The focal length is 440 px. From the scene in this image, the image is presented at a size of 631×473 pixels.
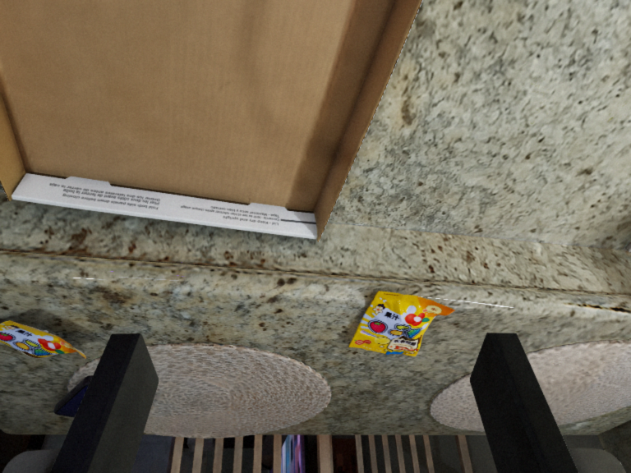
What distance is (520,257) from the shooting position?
22.79 inches

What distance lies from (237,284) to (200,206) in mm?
102

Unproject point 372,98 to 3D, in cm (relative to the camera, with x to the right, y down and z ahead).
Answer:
(5.0, -12.1, 38.4)

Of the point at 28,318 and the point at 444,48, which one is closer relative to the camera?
the point at 444,48

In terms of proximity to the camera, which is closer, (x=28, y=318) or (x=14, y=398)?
(x=28, y=318)

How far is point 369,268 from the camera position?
516mm

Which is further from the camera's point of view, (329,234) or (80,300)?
(329,234)

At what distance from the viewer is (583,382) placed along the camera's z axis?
2.279 feet

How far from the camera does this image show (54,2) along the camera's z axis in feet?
1.103

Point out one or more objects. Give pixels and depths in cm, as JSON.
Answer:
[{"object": "chair", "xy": [467, 465], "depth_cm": 135.4}, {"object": "yellow sachet", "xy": [408, 318], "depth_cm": 48.1}, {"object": "round placemat", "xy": [232, 387], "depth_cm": 62.9}, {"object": "multicoloured sachet", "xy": [40, 341], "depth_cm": 46.4}]

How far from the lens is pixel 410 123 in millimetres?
442

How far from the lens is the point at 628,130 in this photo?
0.465 meters

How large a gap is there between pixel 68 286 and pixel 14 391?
1.007 feet

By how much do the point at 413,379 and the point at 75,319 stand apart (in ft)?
1.523

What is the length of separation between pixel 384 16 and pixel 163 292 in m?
0.328

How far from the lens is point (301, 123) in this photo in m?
0.433

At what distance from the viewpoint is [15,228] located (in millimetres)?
455

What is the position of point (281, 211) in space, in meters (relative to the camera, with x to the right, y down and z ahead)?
(-0.040, -0.030, 0.517)
